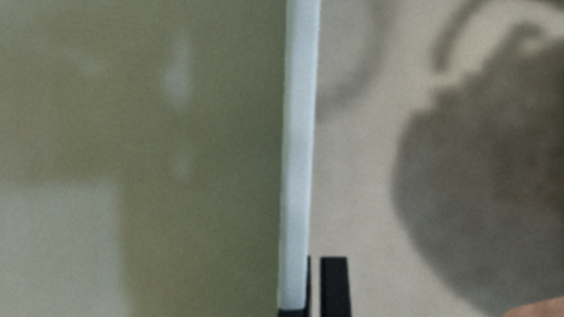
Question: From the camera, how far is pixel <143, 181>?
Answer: The camera is 30.0 cm from pixel <143, 181>.

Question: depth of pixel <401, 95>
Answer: 28.4 cm or so.

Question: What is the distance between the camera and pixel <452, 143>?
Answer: Depth: 29.5 cm.

